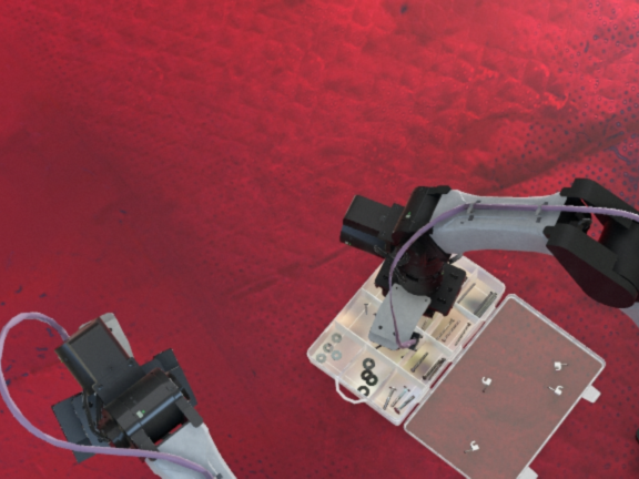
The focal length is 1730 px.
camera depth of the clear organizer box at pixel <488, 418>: 2.22 meters
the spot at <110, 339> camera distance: 1.71 meters
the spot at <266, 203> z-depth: 2.37 meters
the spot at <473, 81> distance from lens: 2.45 meters
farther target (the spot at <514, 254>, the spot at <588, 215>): the spot at <514, 254>
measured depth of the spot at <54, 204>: 2.37 meters
